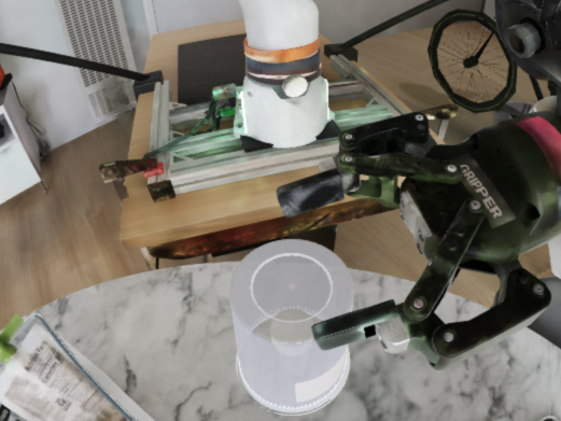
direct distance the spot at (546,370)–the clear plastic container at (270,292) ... 33.8 centimetres.
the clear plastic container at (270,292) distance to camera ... 22.5 centimetres.
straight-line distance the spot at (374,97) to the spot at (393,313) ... 64.4 centimetres.
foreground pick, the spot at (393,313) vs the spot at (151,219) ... The spot at (393,313).
